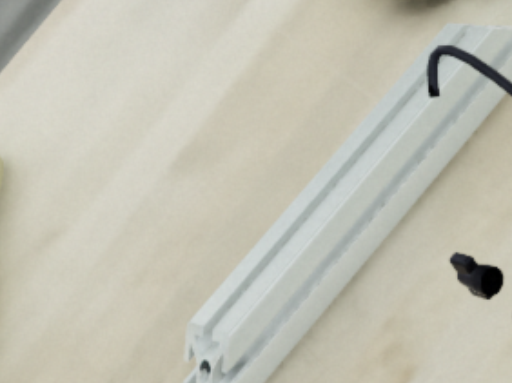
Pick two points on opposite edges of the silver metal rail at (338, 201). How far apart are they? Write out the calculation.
True span ≈ 5.0 cm
Opposite edges: (312, 179), (384, 239)
Span in pixels = sqrt((384 - 312)^2 + (239 - 179)^2) = 94 px
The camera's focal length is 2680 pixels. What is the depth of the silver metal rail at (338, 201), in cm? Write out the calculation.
Distance from the camera = focal length * true span / span in pixels = 2680 * 5.0 / 94 = 142.6 cm
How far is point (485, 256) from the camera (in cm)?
136.9
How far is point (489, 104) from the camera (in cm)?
146.5
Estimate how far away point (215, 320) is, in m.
1.384
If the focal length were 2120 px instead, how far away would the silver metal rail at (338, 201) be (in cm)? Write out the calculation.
Distance from the camera = focal length * true span / span in pixels = 2120 * 5.0 / 94 = 112.8 cm
